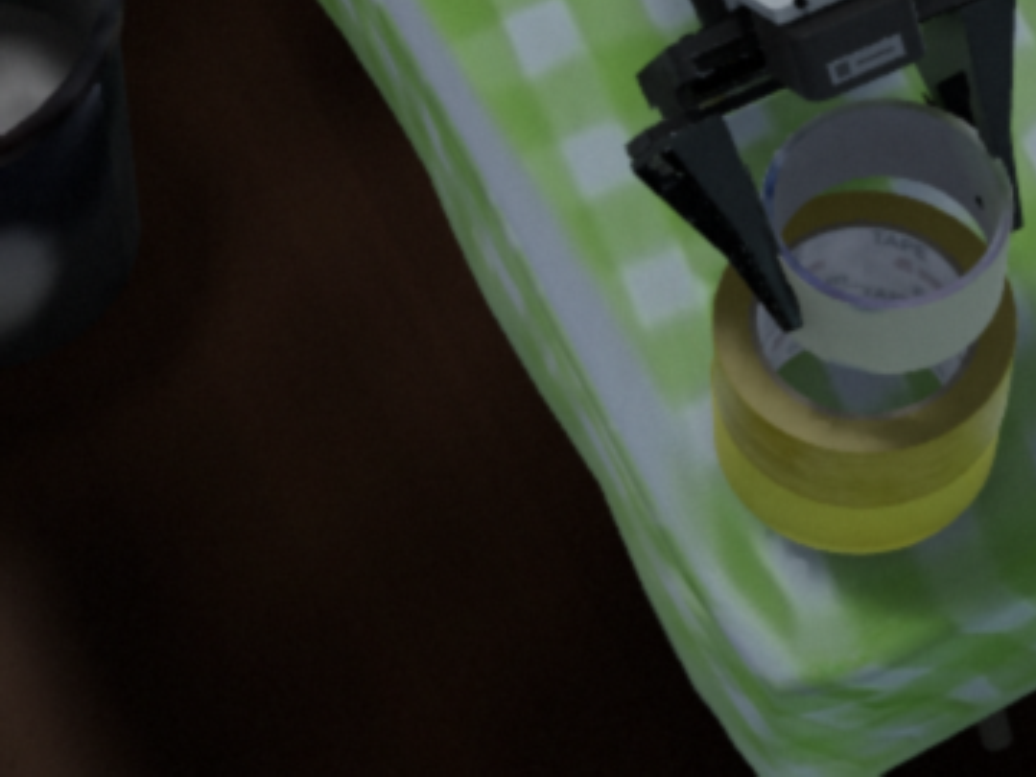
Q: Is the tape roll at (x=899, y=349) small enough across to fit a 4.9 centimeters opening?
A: no
